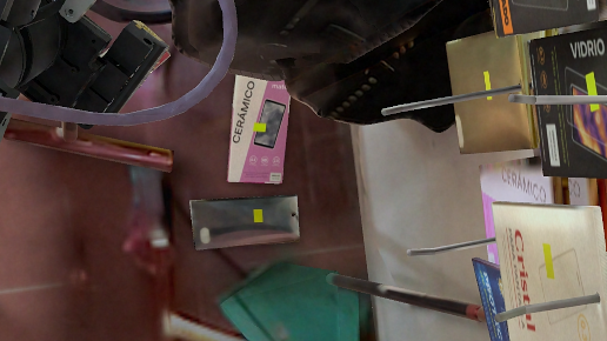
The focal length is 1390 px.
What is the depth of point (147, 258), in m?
2.257
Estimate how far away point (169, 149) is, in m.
2.266
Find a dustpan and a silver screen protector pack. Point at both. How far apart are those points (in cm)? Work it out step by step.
Dustpan: at (267, 302), depth ≈ 223.0 cm
Silver screen protector pack: at (227, 231), depth ≈ 226.5 cm
Difference in the image plane ≈ 12.9 cm
Depth difference = 226.5 - 223.0 = 3.5 cm
Distance = √(difference in the image plane² + depth difference²) = √(12.9² + 3.5²) = 13.4 cm
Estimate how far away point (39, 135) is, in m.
2.188
